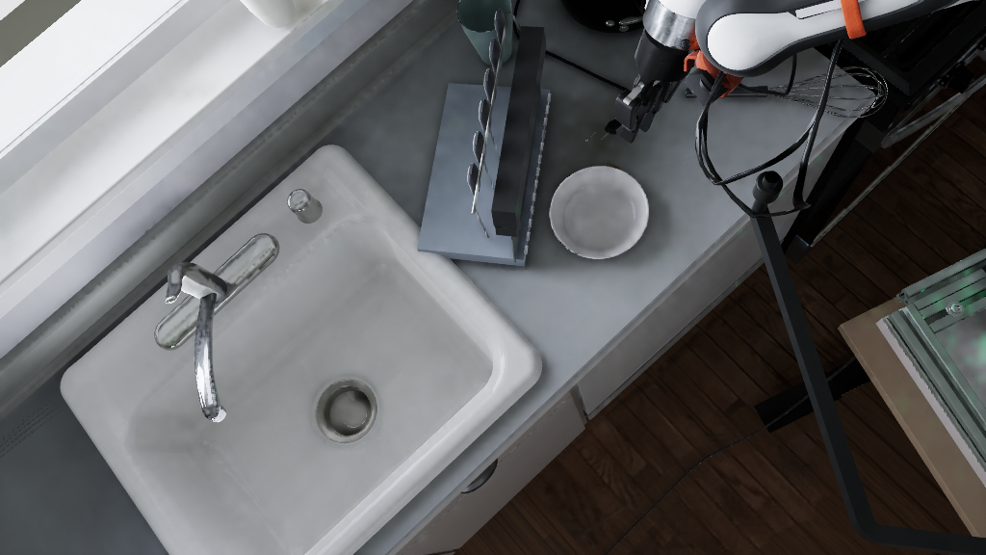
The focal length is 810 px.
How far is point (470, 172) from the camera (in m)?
1.159
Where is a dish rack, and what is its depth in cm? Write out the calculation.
Location: (487, 162)
Opposite edges: (440, 127), (542, 146)
Apparent size = sqrt((542 - 440)**2 + (146 - 127)**2) = 104 px
Actual size ~ 17.8 cm
Depth = focal length * actual size / apparent size = 810 * 17.8 / 104 = 138.6 cm
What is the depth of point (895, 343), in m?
1.298
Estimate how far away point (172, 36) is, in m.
1.171
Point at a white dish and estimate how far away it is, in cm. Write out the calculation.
Location: (587, 203)
Opposite edges: (550, 212), (648, 212)
Apparent size = 648 - 550 = 98 px
Actual size ~ 15.4 cm
Depth = focal length * actual size / apparent size = 810 * 15.4 / 98 = 127.3 cm
